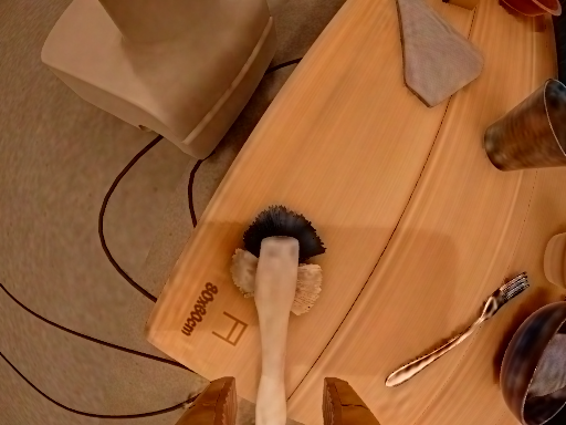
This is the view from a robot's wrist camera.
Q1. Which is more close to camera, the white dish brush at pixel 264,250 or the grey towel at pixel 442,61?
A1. white dish brush

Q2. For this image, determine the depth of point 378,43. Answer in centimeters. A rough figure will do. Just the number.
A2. 23

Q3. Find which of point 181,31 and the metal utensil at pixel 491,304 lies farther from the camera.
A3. point 181,31

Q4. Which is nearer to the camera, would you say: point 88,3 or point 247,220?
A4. point 247,220

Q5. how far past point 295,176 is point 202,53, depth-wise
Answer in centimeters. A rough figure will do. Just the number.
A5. 18

